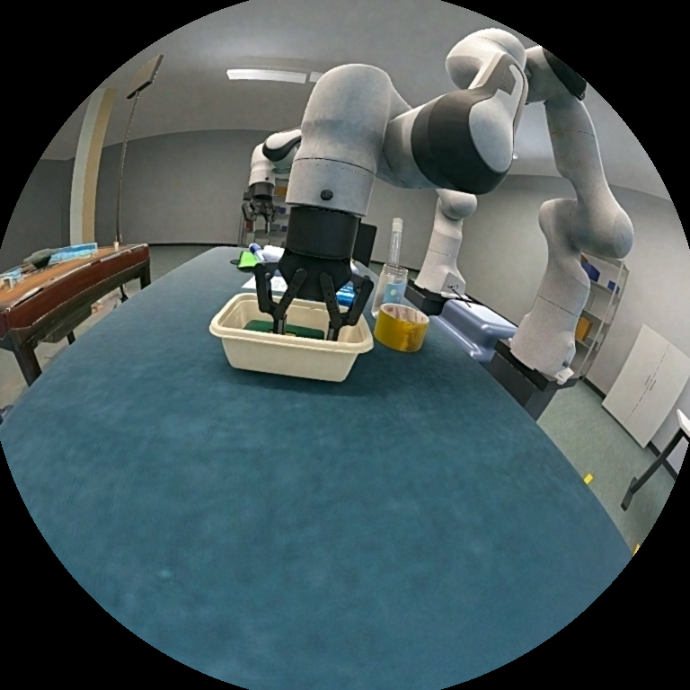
Prompt: What's the distance to the yellow tape roll at column 397, row 322 from the camera position? Measure in cm. Return JSON.
Response: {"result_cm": 38.4}

Prompt: What distance is the surface at column 249, row 562 from the camera at? Measure in cm. Return JSON.
Response: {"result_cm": 10.4}

Prompt: Say the depth of the surface at column 532, row 521. Measure in cm. Return JSON.
Response: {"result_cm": 14.3}

Prompt: Please determine whether the surface at column 303, row 267 is closer to the camera than the surface at column 214, row 496. Return JSON.
Response: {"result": false}

Prompt: What distance separates the surface at column 340, row 474 from the camera? Measure in cm. Return JSON.
Response: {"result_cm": 18.4}

Prompt: Can you tell how far the surface at column 327, row 462 is from the camera? Measure in cm. Return JSON.
Response: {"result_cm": 19.3}

Prompt: Determine whether the surface at column 201, row 309 is positioned at a distance of less than 20 cm from the camera. Return JSON.
Response: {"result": false}

